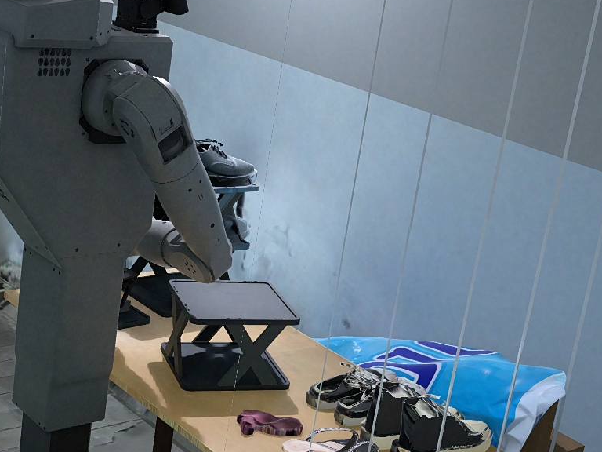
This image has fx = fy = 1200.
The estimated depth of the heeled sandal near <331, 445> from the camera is 2.57 metres.
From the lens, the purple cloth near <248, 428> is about 2.59 metres away.
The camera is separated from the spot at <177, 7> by 2.51 metres.
